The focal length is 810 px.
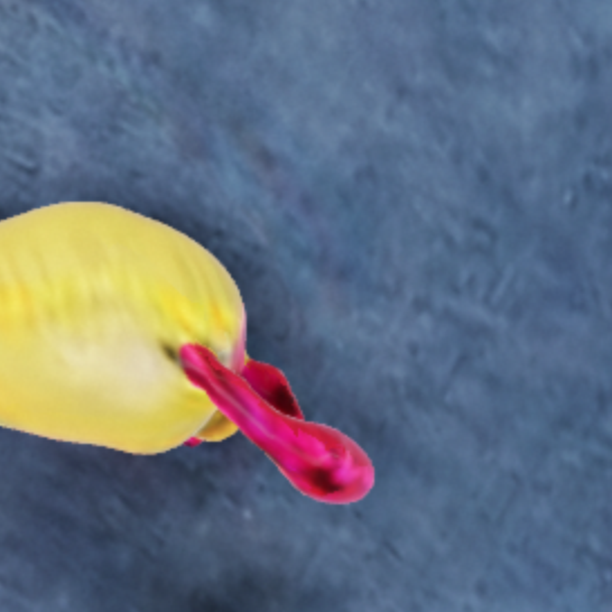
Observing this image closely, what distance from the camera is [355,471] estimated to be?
0.12 metres

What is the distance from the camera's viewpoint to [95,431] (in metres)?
0.12

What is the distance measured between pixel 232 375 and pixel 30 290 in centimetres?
3.1

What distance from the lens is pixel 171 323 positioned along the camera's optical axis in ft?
0.38

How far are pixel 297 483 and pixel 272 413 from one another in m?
0.01

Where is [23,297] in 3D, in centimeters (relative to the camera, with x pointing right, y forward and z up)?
(-4.0, 11.2, 0.1)

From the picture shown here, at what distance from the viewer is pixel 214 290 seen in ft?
0.41

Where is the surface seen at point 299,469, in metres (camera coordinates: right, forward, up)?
(-0.001, 0.118, -0.024)

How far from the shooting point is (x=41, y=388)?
4.46 inches

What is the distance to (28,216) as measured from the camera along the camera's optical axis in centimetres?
12.3

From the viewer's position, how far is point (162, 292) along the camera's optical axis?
0.12 m

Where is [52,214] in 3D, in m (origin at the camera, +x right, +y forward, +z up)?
(-0.039, 0.121, 0.014)

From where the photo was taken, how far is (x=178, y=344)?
0.379 ft

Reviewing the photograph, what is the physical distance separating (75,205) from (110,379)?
3.0 cm

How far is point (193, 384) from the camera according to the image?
0.383 ft
